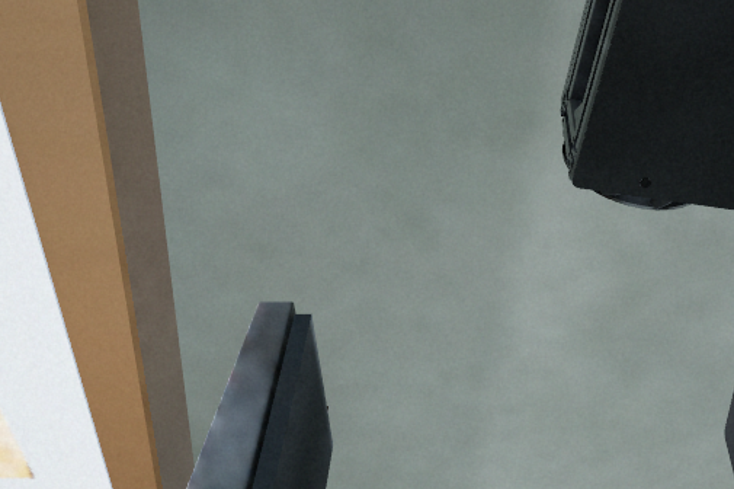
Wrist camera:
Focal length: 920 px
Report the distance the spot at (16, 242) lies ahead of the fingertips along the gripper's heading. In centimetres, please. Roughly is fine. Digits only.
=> 5
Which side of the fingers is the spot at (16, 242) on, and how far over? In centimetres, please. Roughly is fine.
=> 9 left
